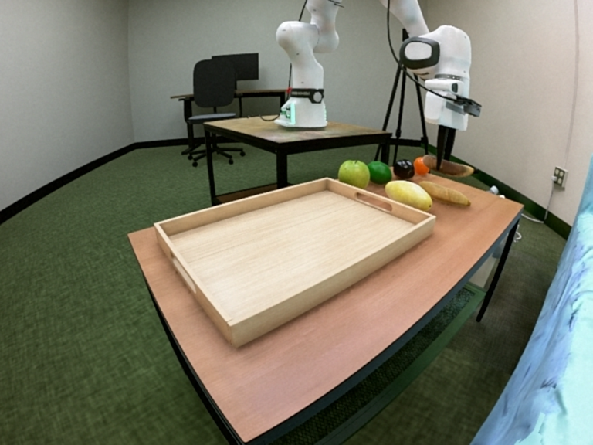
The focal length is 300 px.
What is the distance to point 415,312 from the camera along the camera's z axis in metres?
0.340

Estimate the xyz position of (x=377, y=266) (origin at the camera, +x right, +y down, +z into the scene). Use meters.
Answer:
(0.119, 0.064, 0.423)

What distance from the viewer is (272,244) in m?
0.484

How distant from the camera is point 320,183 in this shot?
0.706 meters

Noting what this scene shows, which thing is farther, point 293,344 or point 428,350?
point 428,350

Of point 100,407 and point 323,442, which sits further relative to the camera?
point 100,407

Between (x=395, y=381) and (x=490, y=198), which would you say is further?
(x=490, y=198)

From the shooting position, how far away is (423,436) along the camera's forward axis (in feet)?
1.797

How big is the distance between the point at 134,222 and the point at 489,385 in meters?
1.908

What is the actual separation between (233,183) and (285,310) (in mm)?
2072

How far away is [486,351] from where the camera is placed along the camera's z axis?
30.23 inches

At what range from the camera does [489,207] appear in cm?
66.6

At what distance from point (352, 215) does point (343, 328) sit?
0.310m

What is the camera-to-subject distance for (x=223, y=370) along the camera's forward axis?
265mm

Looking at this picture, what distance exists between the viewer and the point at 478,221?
58.7 centimetres

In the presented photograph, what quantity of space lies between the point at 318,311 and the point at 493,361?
0.780 meters

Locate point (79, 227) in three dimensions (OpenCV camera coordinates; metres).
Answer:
(-1.406, 0.033, 1.565)
